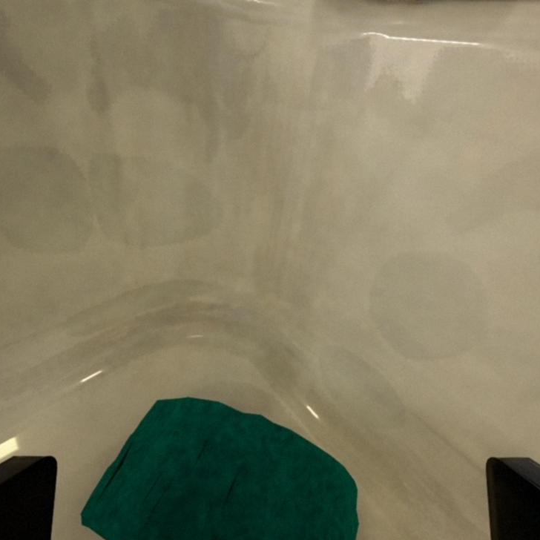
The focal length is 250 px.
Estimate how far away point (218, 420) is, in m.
0.081
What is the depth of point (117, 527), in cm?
6.4
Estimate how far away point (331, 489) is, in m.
0.080
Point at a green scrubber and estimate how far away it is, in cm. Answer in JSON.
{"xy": [189, 473], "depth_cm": 7.0}
